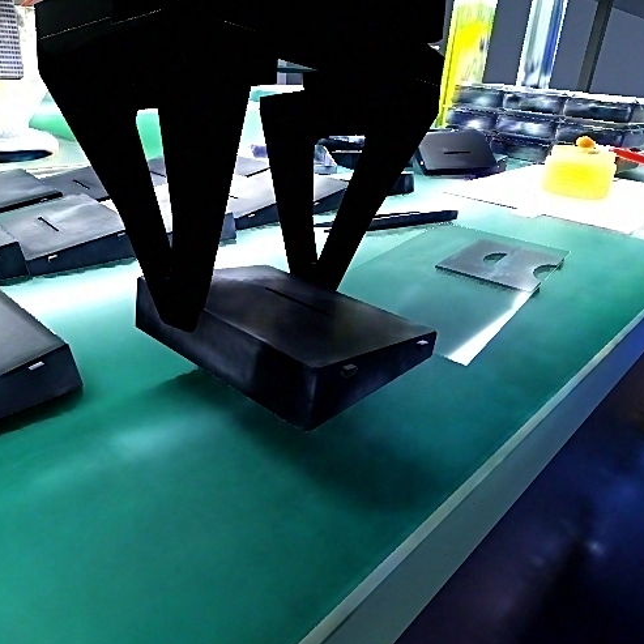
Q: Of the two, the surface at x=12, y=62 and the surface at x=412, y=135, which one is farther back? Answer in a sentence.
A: The surface at x=12, y=62 sits farther back.
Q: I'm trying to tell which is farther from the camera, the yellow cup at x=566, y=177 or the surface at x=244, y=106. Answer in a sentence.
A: It's the yellow cup at x=566, y=177.
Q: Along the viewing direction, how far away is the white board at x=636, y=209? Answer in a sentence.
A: It's 45.5 cm away.
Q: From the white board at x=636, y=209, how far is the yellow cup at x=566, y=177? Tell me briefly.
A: roughly 6.4 cm
